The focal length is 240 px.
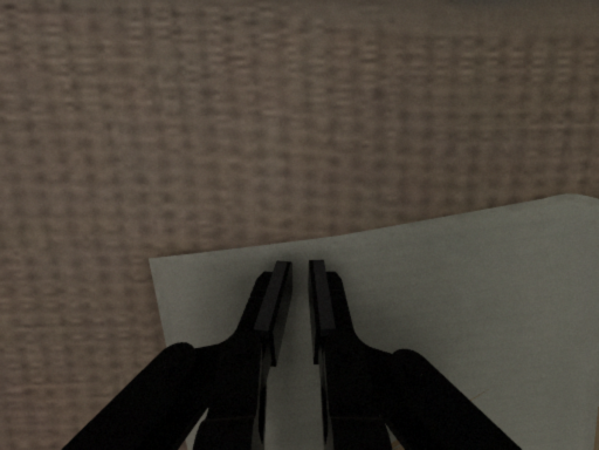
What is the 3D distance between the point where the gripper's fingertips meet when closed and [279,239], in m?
0.024

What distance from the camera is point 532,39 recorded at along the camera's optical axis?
0.362 feet

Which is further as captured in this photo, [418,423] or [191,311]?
[191,311]

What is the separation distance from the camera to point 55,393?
0.418 feet

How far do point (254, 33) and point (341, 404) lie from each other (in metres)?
0.142

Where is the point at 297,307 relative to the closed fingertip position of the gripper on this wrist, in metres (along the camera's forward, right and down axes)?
(0.012, 0.000, 0.015)

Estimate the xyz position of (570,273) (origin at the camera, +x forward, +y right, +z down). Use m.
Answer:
(0.123, 0.140, 0.025)

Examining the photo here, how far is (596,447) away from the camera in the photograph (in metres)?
0.139

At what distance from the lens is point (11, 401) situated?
0.127 metres

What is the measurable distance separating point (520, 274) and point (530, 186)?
4.5 centimetres

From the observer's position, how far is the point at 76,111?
0.357 feet

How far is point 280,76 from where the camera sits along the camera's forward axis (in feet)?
0.359

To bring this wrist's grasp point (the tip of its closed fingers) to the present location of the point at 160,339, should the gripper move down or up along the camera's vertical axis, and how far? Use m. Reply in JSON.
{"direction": "down", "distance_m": 0.032}

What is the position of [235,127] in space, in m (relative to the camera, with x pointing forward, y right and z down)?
(0.112, -0.030, -0.046)

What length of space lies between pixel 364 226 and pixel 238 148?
72 mm

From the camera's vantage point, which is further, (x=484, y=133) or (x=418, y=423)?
(x=484, y=133)

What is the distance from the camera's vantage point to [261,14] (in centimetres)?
10.6

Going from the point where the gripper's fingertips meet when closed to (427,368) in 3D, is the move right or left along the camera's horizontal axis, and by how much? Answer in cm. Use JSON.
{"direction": "right", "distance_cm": 3.7}

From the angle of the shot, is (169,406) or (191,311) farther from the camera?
(191,311)

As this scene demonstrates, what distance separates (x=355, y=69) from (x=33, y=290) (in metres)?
0.190

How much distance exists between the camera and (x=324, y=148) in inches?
4.49

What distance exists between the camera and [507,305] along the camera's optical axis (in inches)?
4.91

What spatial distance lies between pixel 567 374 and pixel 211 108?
233mm

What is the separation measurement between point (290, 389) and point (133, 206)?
123mm

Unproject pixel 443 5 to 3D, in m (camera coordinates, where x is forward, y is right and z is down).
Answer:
(0.107, 0.065, -0.099)
